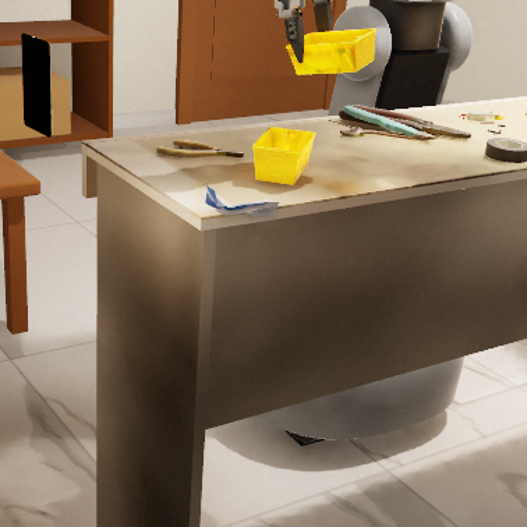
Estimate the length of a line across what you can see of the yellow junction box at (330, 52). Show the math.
Real span ≈ 11.3 cm
Edge pixels: (290, 55), (374, 49)
Span in the image = √((374 - 290)² + (55 - 49)²) = 84 px
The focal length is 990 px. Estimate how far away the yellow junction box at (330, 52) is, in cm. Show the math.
Depth = focal length · real span / span in the image = 990 · 11.3 / 84 = 133.2 cm
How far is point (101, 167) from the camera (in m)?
1.432
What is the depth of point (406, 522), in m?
2.042
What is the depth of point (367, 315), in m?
1.451
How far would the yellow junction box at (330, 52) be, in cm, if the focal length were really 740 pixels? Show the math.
Depth = focal length · real span / span in the image = 740 · 11.3 / 84 = 99.5 cm
